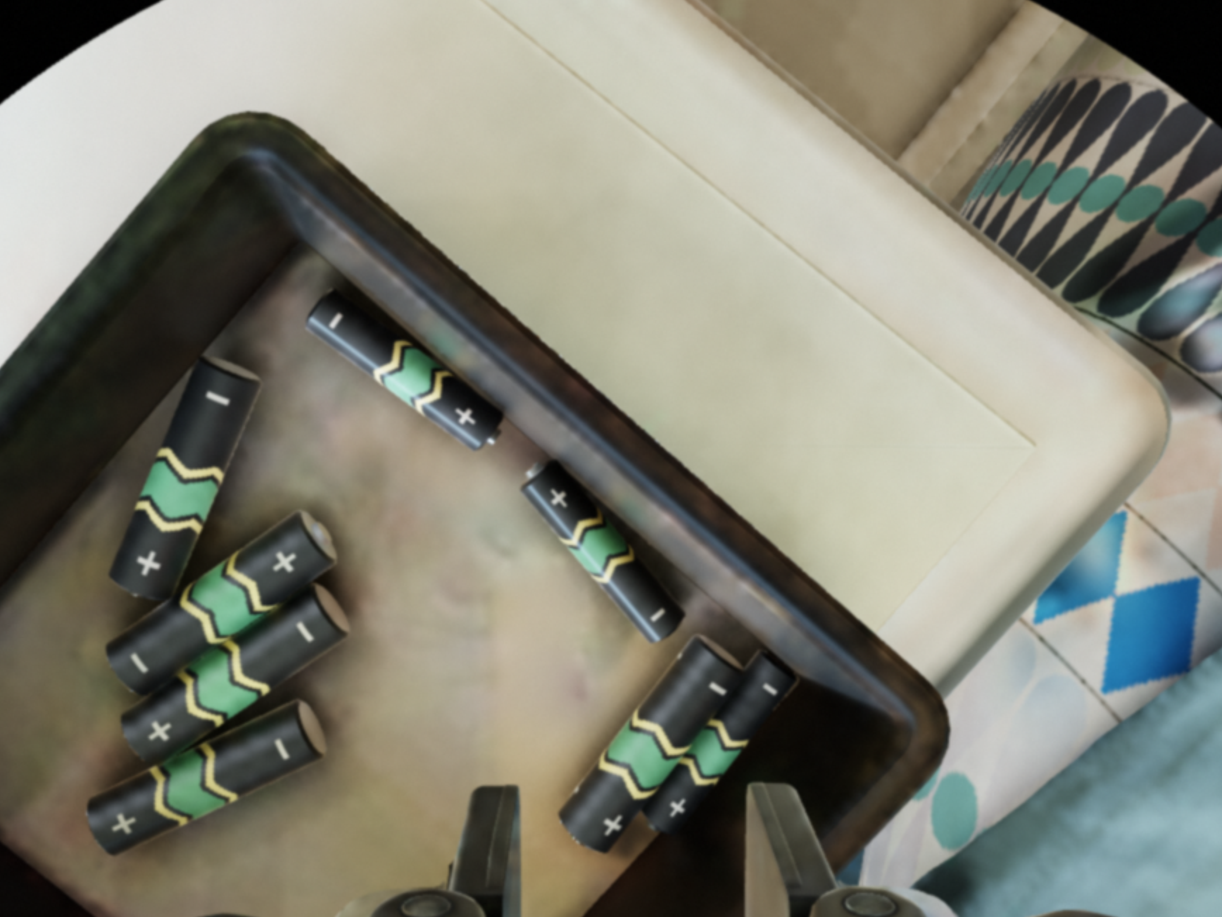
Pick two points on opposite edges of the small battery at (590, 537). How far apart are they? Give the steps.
Real size ~ 4.4 cm
Edge pixels: (530, 466), (672, 633)
Size in the image = sqrt((672 - 530)**2 + (633 - 466)**2) = 219 px
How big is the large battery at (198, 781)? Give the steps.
Real size ~ 4.9 cm
Edge pixels: (91, 832), (319, 724)
Size in the image = sqrt((319 - 91)**2 + (832 - 724)**2) = 252 px
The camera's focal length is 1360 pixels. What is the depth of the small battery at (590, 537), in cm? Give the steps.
Distance = focal length * real size / size in the image = 1360 * 4.4 / 219 = 27.3 cm
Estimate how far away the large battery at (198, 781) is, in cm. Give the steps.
Distance = focal length * real size / size in the image = 1360 * 4.9 / 252 = 26.4 cm
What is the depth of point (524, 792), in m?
0.287
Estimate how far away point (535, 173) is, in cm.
29.4
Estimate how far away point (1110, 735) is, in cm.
31.7
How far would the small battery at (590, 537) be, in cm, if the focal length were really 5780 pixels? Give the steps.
Distance = focal length * real size / size in the image = 5780 * 4.4 / 219 = 116.1 cm
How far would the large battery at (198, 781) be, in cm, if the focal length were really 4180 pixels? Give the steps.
Distance = focal length * real size / size in the image = 4180 * 4.9 / 252 = 81.3 cm
